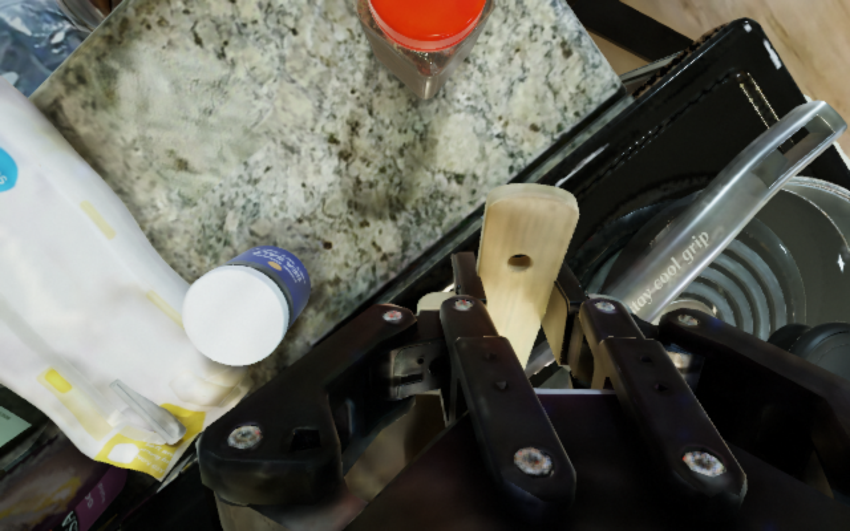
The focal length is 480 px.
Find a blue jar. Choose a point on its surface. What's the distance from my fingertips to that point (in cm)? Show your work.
Where the fingertips would meet: at (503, 280), depth ≈ 17.1 cm
Blue jar: at (295, 283), depth ≈ 34.8 cm
Ahead = object depth − fingertip depth = 34.8 − 17.1 = 17.7 cm
Right of the fingertips ≈ -12.1 cm
Down from the fingertips ≈ 0.8 cm
Total distance = √(ahead² + right² + down²) = √(17.7² + (-12.1)² + 0.8²) = 21.5 cm
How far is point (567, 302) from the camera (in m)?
0.135
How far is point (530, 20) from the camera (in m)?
0.348
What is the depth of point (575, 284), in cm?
14.3
